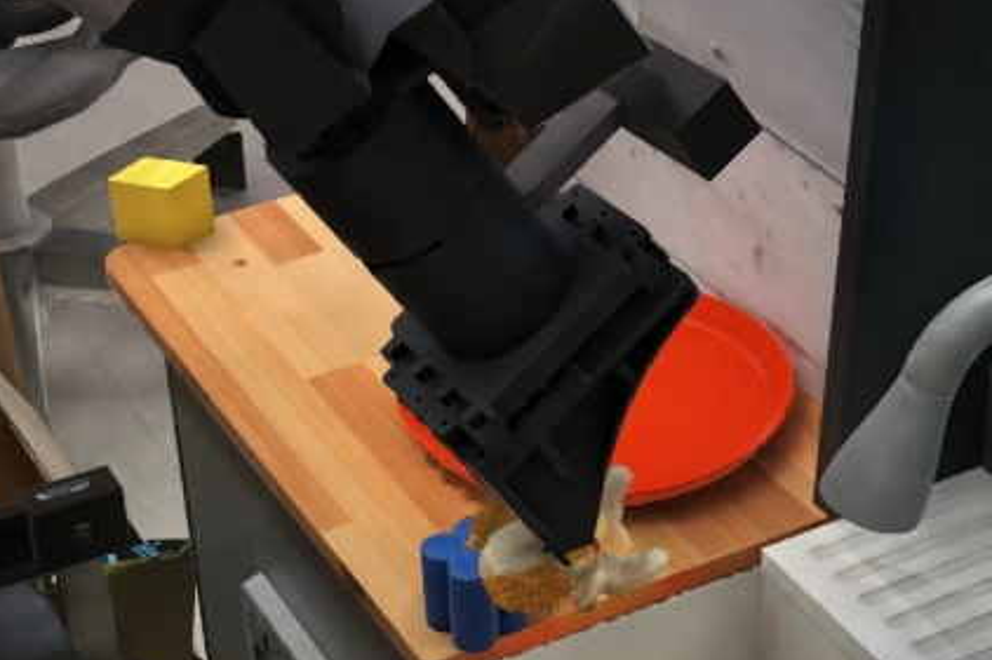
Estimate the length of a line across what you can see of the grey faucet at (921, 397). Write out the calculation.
Physical size ~ 9.5 cm
Endpoints: (858, 525), (980, 281)
Size in pixels = sqrt((980 - 858)**2 + (525 - 281)**2) = 273 px
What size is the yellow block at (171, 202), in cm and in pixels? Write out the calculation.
Physical size ~ 5.3 cm
Endpoints: (113, 210), (211, 198)
Size in pixels = sqrt((211 - 113)**2 + (210 - 198)**2) = 99 px
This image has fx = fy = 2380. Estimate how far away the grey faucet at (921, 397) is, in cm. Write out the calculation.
Depth = focal length * physical size / size in pixels = 2380 * 9.5 / 273 = 82.8 cm
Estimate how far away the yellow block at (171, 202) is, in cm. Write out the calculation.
Depth = focal length * physical size / size in pixels = 2380 * 5.3 / 99 = 127.4 cm
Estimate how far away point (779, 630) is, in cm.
104.8
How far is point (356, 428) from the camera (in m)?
1.13
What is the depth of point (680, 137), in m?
0.78
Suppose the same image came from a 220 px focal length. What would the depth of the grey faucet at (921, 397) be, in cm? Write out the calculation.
Depth = focal length * physical size / size in pixels = 220 * 9.5 / 273 = 7.7 cm
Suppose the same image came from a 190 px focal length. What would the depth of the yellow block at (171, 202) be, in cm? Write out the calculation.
Depth = focal length * physical size / size in pixels = 190 * 5.3 / 99 = 10.2 cm
